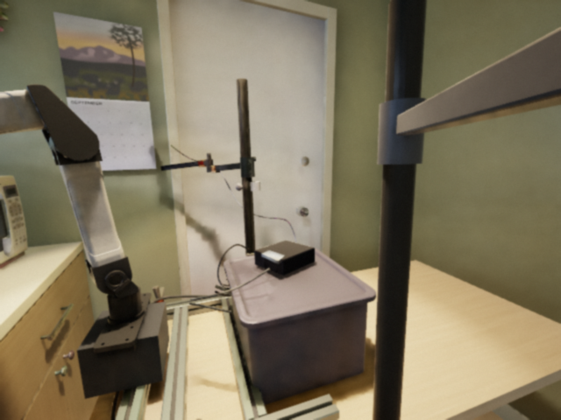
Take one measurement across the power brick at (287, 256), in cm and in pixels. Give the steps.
True size: about 16.1 cm
Edge pixels: (259, 265), (314, 248)
Size in pixels = sqrt((314 - 259)^2 + (265 - 248)^2) = 58 px
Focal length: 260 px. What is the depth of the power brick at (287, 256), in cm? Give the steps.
Distance = focal length * true size / size in pixels = 260 * 16.1 / 58 = 72.2 cm
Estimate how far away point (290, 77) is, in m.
1.458
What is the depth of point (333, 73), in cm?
152.8
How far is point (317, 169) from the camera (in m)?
1.625
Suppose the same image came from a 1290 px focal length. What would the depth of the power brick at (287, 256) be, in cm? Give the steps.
Distance = focal length * true size / size in pixels = 1290 * 16.1 / 58 = 358.1 cm
